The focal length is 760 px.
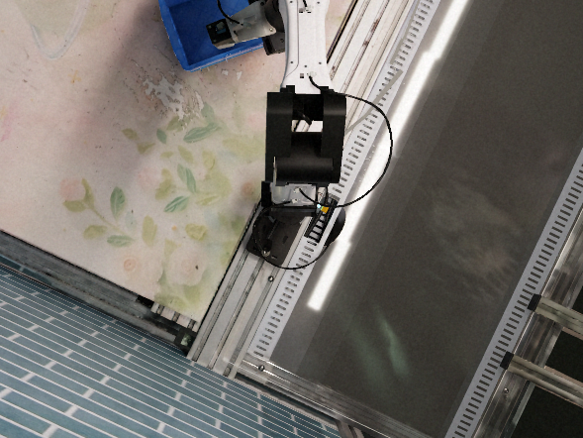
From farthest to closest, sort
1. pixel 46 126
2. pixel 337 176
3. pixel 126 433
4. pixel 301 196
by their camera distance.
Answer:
pixel 46 126 > pixel 301 196 > pixel 337 176 > pixel 126 433

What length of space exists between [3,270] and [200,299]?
0.340m

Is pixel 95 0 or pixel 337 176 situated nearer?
pixel 337 176

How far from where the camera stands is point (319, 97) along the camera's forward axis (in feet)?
2.864

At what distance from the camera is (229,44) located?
44.52 inches

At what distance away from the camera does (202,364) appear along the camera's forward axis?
1.310m

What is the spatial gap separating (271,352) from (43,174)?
49.4 cm

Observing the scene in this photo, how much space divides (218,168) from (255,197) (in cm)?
8.1

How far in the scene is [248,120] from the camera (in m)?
1.313

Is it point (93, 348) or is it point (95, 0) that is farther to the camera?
point (95, 0)

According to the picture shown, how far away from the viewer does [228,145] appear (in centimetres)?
131.1

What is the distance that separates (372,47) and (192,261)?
1.584 feet

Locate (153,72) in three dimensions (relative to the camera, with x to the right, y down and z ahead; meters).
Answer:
(-0.235, -0.250, 1.305)

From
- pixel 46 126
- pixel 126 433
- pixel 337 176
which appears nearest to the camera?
pixel 126 433

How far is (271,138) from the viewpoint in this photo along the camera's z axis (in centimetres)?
87.6

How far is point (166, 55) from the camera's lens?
51.43 inches

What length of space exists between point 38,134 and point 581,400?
3.395 feet

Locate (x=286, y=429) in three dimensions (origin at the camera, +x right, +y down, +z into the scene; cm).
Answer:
(-0.7, 31.7, 114.7)

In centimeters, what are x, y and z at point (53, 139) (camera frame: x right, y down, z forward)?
(-40.4, -13.6, 129.7)

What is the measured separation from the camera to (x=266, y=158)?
35.13 inches

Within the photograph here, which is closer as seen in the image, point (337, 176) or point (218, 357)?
point (337, 176)

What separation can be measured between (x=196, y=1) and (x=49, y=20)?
0.250 meters

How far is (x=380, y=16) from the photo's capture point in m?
1.334
